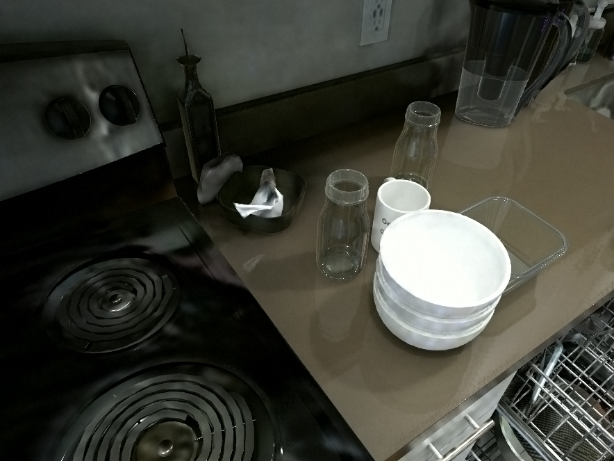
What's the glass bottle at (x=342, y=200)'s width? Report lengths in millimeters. ~72 millimeters
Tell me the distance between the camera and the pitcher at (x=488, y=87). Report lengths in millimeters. ~1020 millimeters
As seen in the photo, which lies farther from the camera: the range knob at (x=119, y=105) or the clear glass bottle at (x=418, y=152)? the clear glass bottle
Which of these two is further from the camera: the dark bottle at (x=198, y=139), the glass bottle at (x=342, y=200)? the dark bottle
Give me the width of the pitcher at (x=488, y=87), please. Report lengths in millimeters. ~196 millimeters
